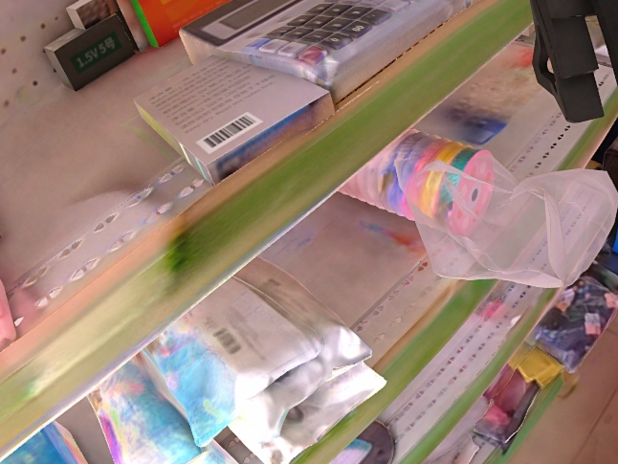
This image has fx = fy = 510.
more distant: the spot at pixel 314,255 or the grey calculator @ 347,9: the spot at pixel 314,255
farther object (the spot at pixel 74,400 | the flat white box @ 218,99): the flat white box @ 218,99
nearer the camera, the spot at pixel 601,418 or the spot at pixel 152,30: the spot at pixel 152,30
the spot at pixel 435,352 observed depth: 50.0 centimetres
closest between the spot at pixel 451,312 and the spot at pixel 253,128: the spot at pixel 253,128
